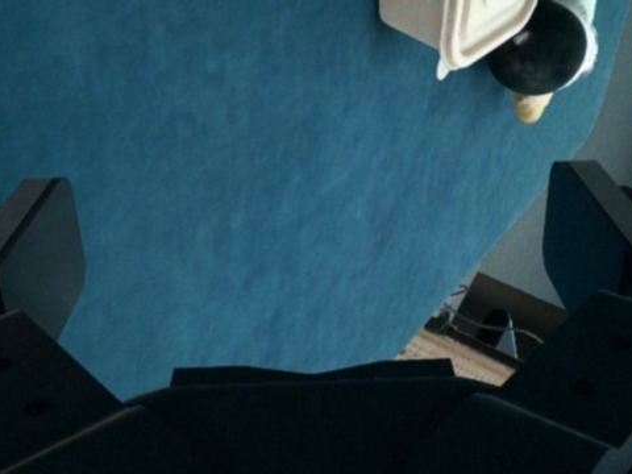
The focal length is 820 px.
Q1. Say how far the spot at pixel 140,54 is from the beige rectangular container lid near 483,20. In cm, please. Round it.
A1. 23

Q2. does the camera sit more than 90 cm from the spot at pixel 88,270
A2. No

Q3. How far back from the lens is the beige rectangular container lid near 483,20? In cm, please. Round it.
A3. 49

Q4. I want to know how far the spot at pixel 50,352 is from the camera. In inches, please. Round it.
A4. 3

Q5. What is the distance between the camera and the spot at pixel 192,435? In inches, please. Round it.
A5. 3

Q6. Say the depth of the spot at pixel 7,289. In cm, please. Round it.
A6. 12

